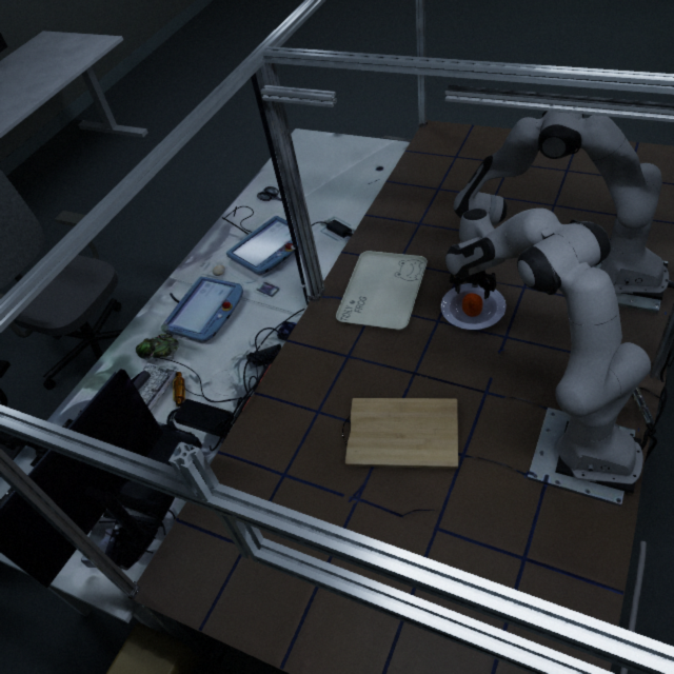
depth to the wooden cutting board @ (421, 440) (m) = 1.95
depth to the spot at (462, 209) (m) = 2.24
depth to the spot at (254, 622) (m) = 1.69
